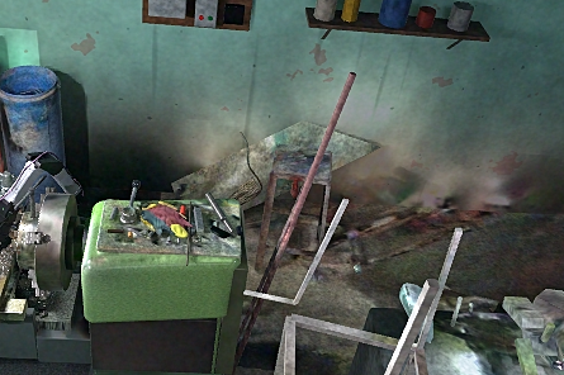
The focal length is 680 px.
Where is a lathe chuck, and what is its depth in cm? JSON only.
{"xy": [41, 235], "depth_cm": 256.4}
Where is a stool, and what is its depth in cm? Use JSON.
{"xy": [288, 157], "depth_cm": 385.3}
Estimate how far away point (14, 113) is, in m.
3.657
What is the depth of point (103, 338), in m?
2.823
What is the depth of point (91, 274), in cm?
251.4
